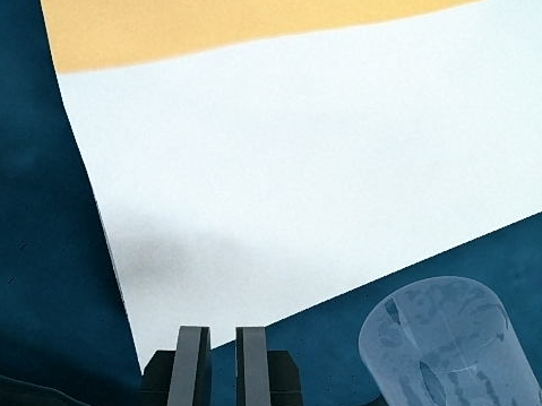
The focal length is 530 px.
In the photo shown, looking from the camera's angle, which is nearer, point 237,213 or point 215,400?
point 237,213

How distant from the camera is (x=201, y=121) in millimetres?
144

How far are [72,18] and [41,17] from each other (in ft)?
0.20

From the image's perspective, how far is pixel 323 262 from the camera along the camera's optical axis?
189mm

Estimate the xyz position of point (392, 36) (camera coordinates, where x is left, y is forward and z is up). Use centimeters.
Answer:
(-3.4, 15.4, 4.8)

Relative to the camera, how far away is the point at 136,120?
0.14 meters

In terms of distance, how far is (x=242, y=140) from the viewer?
15.2cm

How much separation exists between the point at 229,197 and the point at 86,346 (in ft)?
0.28

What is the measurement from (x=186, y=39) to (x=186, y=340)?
0.07m

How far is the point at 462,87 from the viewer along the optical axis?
17.6 centimetres

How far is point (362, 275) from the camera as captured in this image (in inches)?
7.96

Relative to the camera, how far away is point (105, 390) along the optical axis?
19.7 cm

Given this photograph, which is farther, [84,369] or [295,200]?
[84,369]

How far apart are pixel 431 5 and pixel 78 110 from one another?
102 mm

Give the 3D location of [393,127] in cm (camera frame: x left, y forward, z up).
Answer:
(-3.9, 17.2, 2.4)

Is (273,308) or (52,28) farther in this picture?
(273,308)

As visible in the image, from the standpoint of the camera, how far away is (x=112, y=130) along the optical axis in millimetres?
134
